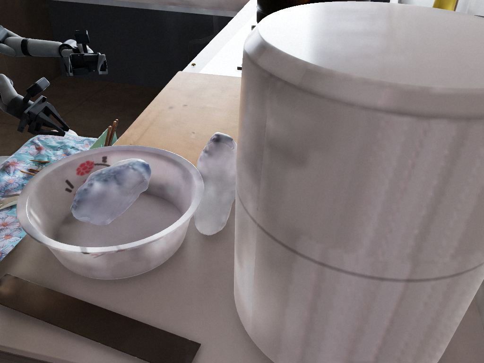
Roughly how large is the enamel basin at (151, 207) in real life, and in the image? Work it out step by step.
Actual span ~ 21.3 cm
Edges: (16, 212), (195, 212)
Apparent span = 195 - 16 = 179 px
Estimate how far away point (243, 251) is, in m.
0.381
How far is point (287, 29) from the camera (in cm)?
30.7
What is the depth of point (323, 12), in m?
0.352
